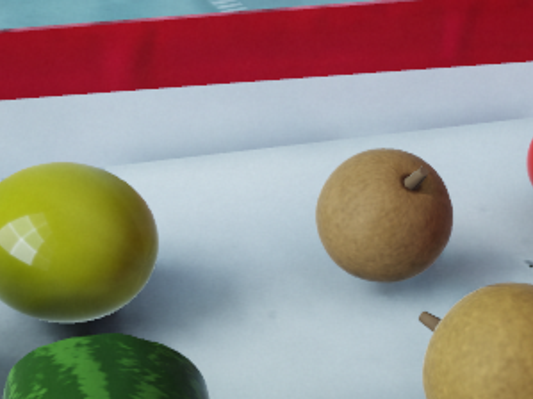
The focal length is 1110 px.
How wide is the small brown longan at pixel (384, 198), for grasping purposes? No need to be exact.
Answer: 3 cm
Distance between the yellowish brown fruit at pixel (514, 362) and the small brown longan at pixel (384, 198) please
Options: 6 cm | 8 cm | 4 cm | 2 cm
Answer: 6 cm
How far does the small brown longan at pixel (384, 198) lie from the point of view of this shot?
Options: 21 cm | 40 cm | 11 cm | 6 cm
Answer: 21 cm
How far back from the lens is the yellowish brown fruit at pixel (514, 362)?
Options: 11 cm | 7 cm | 25 cm | 16 cm
Answer: 16 cm
